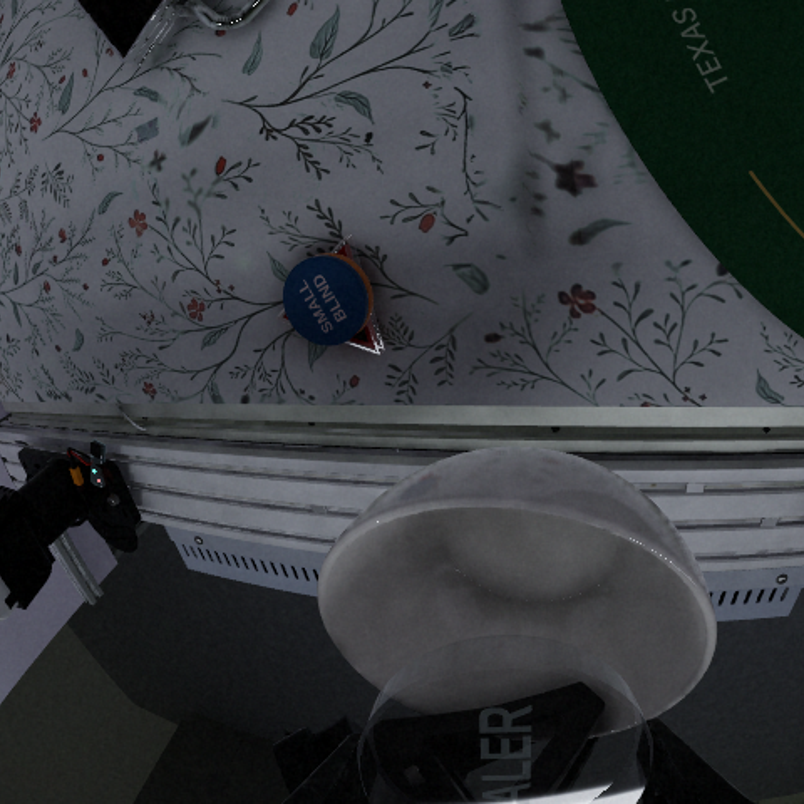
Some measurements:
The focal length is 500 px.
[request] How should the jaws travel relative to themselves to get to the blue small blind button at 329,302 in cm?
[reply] left 8.6 centimetres, then up 7.9 centimetres, then forward 18.6 centimetres
